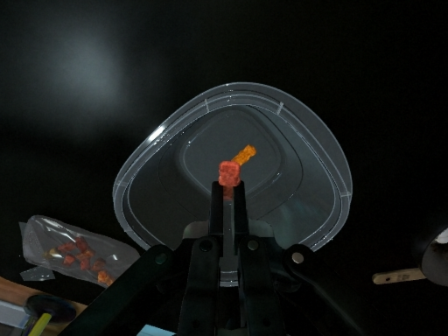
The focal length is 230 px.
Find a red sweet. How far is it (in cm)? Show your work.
Location: (233, 178)
Opposite edges: (218, 180), (240, 180)
Span in the image = 240 - 218 = 22 px
Physical span ≈ 1.2 cm
Depth = focal length × physical span / span in the image = 230 × 1.2 / 22 = 12.5 cm
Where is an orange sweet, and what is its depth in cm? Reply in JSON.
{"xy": [244, 155], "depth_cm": 23.3}
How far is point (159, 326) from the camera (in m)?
0.412
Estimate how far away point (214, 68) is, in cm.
20.2
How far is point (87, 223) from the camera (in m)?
0.291
